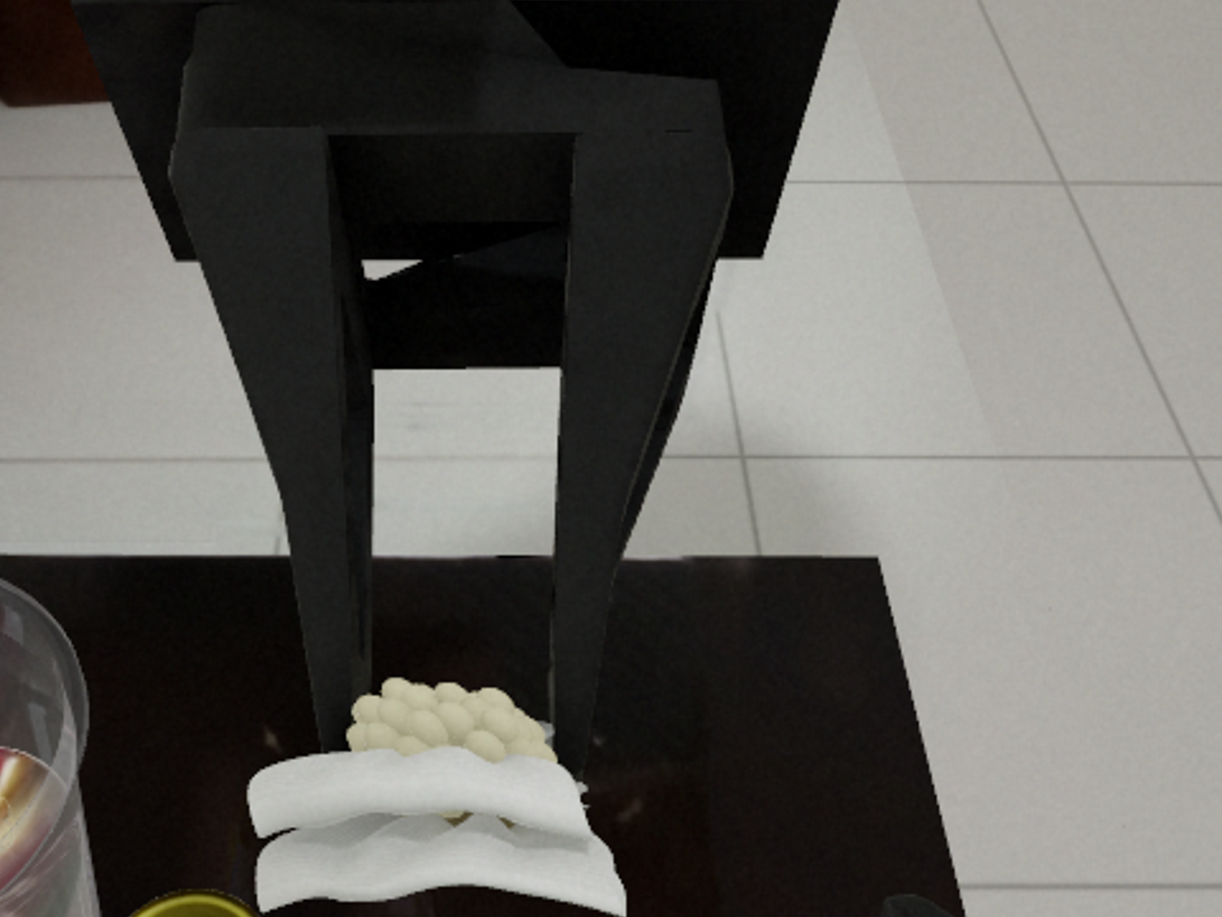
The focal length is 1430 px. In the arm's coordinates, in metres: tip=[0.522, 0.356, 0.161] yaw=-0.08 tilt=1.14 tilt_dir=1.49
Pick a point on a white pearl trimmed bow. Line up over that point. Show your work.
White pearl trimmed bow: pixel (423, 793)
Spot straight below the gripper: below the picture
Gap right in the picture ≈ -0.001 m
Gap up in the picture ≈ 0.027 m
Picture right, in the arm's axes = (cos(yaw), sin(yaw)) = (cos(-0.08), sin(-0.08)) = (0.997, -0.080)
Picture up, in the arm's axes = (-sin(yaw), cos(yaw)) = (0.080, 0.997)
Move = gap right × picture right + gap up × picture up = -0.001 × (0.997, -0.080) + 0.027 × (0.080, 0.997) = (0.001, 0.027) m
New position = tip + move = (0.522, 0.356) + (0.001, 0.027) = (0.523, 0.383) m
Distance to move = √(0.001² + 0.027²) = 0.027 m
Lined up to begin with (within 0.02 m)? 0.027 ≥ 0.02, so no
